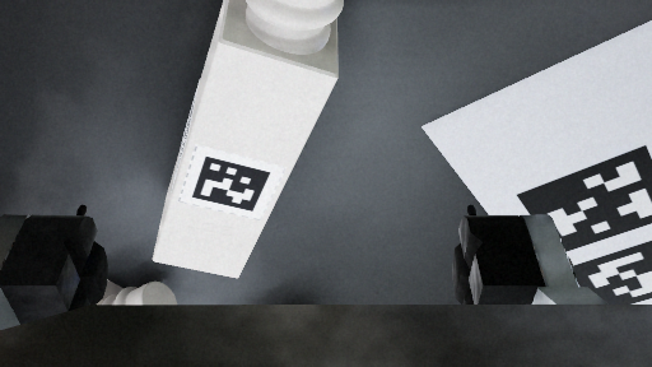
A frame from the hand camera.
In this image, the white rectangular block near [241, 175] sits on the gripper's left.
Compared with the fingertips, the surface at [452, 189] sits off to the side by 5.7 centimeters right.
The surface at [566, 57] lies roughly 12.6 centimeters from the fingertips.
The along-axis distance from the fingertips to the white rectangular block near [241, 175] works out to 6.3 centimeters.
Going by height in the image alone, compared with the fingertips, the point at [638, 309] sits lower.
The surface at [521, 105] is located 12.5 centimeters from the end effector's fingertips.
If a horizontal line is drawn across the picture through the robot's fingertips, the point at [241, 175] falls above it.
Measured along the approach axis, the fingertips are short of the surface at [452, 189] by 10.0 centimeters.
